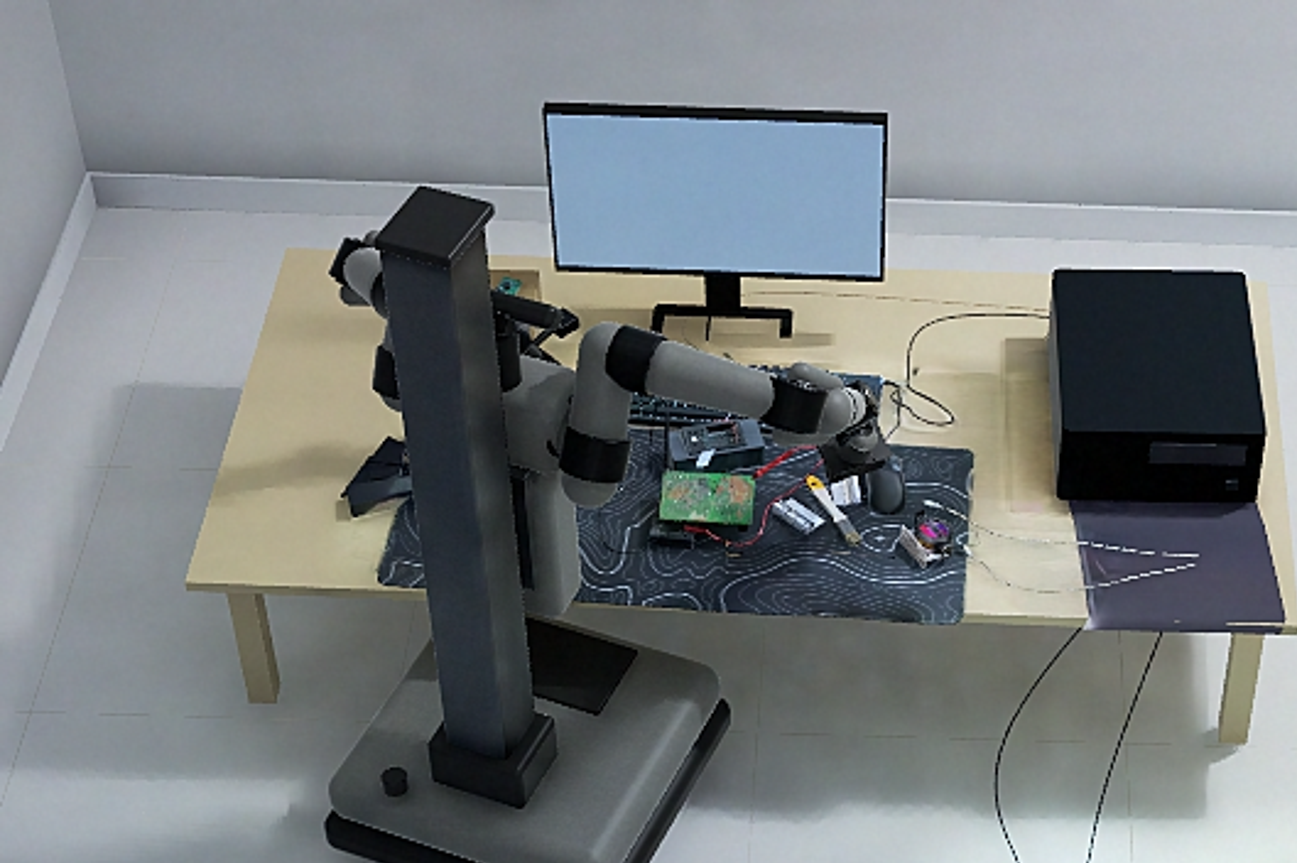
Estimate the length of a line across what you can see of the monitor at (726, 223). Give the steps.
Physical size ≈ 54.7 cm
Endpoints: (552, 218), (884, 228)
Size in the image = √((884 − 552)² + (228 − 218)²) = 332 px
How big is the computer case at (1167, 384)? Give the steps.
Physical size ≈ 33.6 cm
Endpoints: (1049, 384), (1259, 384)
Size in the image = 1259 − 1049 = 210 px
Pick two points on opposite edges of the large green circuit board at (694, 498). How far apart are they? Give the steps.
Physical size ≈ 14.2 cm
Endpoints: (662, 496), (752, 504)
Size in the image = √((752 − 662)² + (504 − 496)²) = 90 px
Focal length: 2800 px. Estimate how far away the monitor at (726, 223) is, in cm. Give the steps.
Distance = focal length × physical size ÷ size in the image = 2800 × 54.7 ÷ 332 = 461.3 cm
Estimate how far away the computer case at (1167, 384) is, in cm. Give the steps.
Distance = focal length × physical size ÷ size in the image = 2800 × 33.6 ÷ 210 = 448.0 cm
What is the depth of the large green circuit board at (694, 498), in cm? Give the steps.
Distance = focal length × physical size ÷ size in the image = 2800 × 14.2 ÷ 90 = 441.8 cm
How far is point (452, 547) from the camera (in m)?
3.874
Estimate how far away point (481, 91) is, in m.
5.348
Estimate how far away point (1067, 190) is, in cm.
542.4
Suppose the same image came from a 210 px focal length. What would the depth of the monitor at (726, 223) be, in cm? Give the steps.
Distance = focal length × physical size ÷ size in the image = 210 × 54.7 ÷ 332 = 34.6 cm
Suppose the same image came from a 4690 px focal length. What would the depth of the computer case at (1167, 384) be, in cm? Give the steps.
Distance = focal length × physical size ÷ size in the image = 4690 × 33.6 ÷ 210 = 750.4 cm
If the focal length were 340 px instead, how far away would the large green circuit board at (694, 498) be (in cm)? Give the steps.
Distance = focal length × physical size ÷ size in the image = 340 × 14.2 ÷ 90 = 53.6 cm
